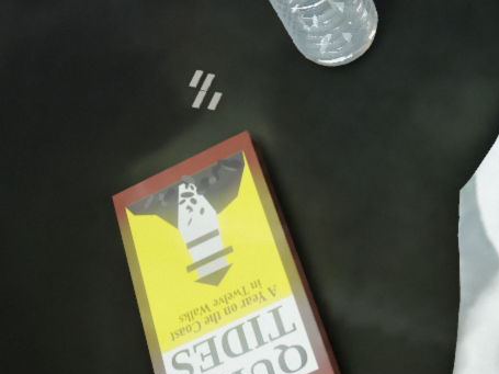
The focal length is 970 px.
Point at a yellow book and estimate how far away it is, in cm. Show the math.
Pixel: (220, 281)
Endpoints: (141, 318), (299, 261)
Size in the image = √((299 − 141)² + (318 − 261)²) = 168 px
Actual size ≈ 10.7 cm
Distance from the camera = focal length × actual size ÷ size in the image = 970 × 10.7 ÷ 168 = 61.8 cm
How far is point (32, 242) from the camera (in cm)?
69.8
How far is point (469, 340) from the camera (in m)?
0.514
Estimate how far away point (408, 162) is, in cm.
61.4
